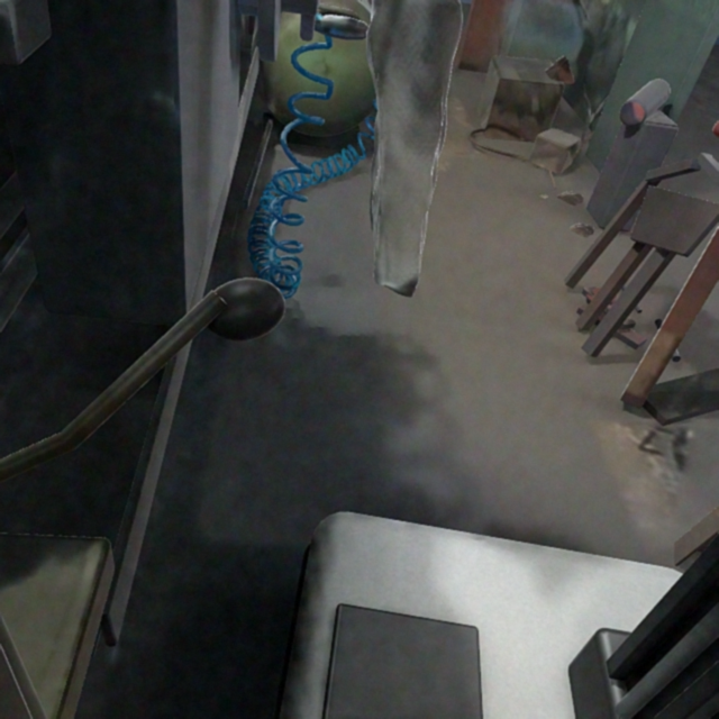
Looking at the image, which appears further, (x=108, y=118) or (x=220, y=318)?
(x=108, y=118)

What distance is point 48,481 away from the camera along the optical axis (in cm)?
67.3

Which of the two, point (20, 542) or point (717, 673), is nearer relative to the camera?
point (717, 673)

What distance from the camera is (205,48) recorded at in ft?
1.857

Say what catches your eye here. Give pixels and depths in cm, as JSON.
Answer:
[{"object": "white rag", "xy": [410, 155], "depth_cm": 58.7}, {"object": "black knob lever", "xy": [234, 320], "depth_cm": 30.9}, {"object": "blue coiled air hose", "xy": [275, 201], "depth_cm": 108.7}]

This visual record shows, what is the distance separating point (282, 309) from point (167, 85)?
0.787 feet

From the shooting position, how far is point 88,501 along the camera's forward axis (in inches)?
26.07

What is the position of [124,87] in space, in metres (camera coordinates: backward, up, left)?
(-0.454, 0.195, 0.169)

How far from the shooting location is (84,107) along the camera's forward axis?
1.516ft

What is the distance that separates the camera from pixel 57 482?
67.4 cm

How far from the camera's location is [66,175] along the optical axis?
0.495m

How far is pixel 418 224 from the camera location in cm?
62.4

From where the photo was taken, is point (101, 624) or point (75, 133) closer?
point (75, 133)

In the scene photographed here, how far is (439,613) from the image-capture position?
0.671 meters

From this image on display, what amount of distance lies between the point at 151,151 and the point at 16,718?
0.380 metres

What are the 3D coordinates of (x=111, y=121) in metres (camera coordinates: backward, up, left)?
(-0.470, 0.176, 0.184)

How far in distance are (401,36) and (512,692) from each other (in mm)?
612

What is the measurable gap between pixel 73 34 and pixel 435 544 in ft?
1.976
